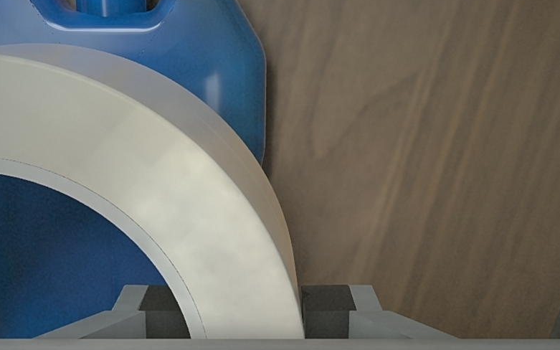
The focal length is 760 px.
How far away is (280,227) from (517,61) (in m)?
0.120

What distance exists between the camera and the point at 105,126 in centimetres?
12.5

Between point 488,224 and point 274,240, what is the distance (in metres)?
0.135

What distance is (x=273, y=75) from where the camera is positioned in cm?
23.5

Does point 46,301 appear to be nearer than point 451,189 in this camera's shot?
Yes

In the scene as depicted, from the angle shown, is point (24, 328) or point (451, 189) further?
point (451, 189)

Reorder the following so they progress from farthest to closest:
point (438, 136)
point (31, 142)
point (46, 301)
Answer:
point (438, 136)
point (46, 301)
point (31, 142)

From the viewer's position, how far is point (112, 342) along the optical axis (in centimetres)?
10.5

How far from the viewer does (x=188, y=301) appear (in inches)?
5.14

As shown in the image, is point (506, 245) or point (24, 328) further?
point (506, 245)

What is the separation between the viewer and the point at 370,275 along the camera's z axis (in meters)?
0.250

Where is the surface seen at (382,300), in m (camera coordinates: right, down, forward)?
(0.034, 0.041, 0.252)

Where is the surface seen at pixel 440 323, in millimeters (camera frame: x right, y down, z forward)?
(54, 50, 255)

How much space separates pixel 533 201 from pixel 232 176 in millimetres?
148

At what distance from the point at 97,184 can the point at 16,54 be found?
26 millimetres

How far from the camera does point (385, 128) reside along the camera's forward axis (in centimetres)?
24.0

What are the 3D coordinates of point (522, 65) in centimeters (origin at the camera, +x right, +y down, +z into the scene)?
(7.5, -3.4, 23.8)

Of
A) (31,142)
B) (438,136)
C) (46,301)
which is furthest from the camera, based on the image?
(438,136)

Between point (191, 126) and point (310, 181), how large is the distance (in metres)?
0.111

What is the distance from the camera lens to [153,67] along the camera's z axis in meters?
0.208

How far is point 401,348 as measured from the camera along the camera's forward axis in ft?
0.334

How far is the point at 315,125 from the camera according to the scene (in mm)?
239

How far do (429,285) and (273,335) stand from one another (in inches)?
5.11
